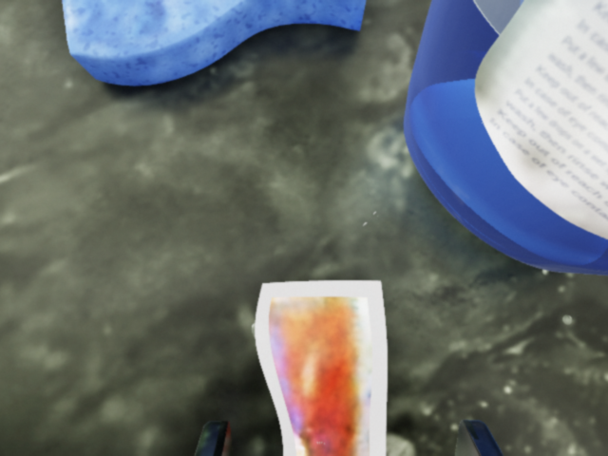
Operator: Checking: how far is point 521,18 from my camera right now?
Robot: ~8.0 centimetres
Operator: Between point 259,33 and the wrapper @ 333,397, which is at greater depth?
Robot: Point 259,33
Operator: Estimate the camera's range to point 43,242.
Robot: ~15.8 centimetres
